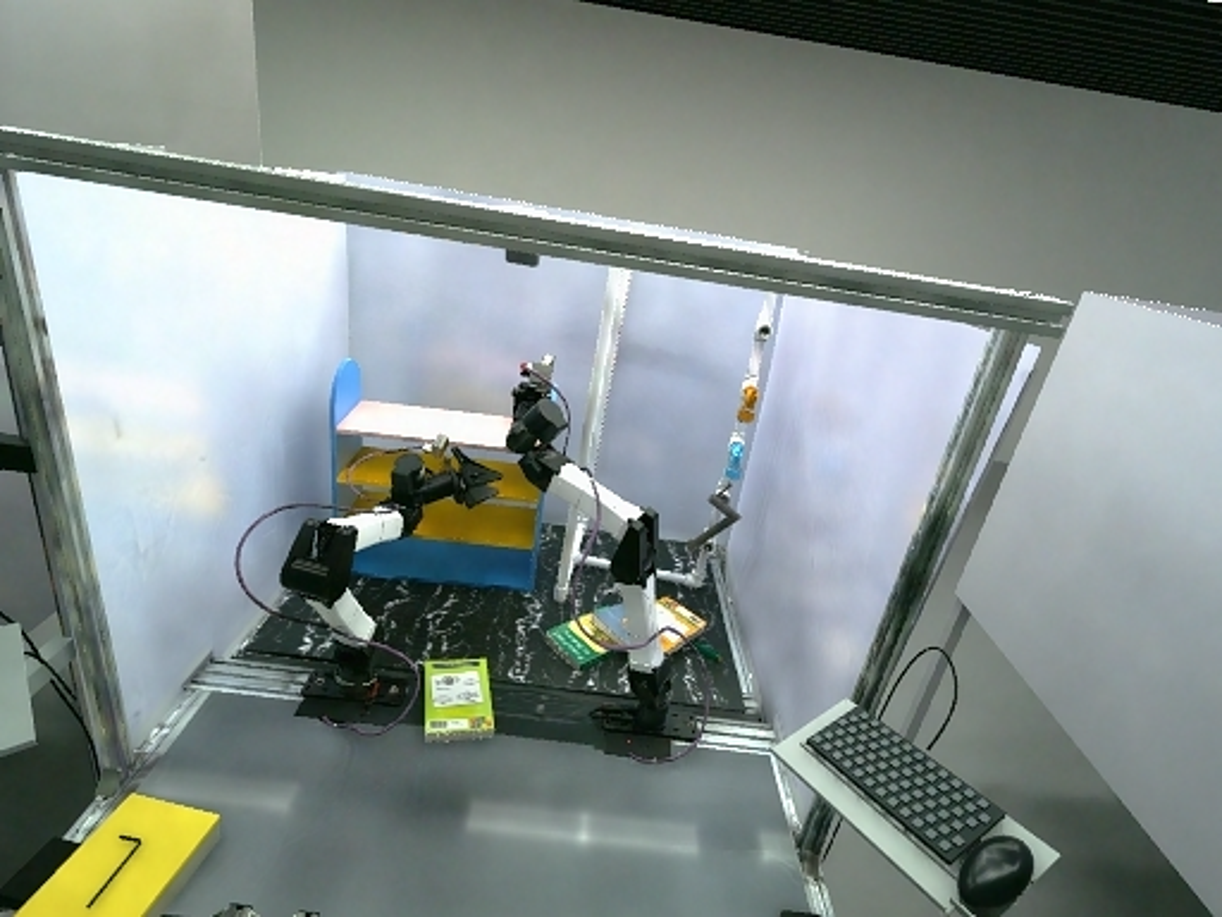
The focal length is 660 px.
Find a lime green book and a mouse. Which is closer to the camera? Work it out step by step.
Lime green book: pixel (449, 710), depth ~ 130.4 cm
Mouse: pixel (1010, 860), depth ~ 69.4 cm
Depths: 69.4 < 130.4
Answer: mouse
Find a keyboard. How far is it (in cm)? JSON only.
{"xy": [858, 743], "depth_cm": 87.3}
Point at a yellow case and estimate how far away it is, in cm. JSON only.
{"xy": [79, 879], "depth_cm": 90.7}
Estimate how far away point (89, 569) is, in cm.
94.9
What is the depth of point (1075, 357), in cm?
179.6
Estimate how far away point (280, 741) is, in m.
1.21
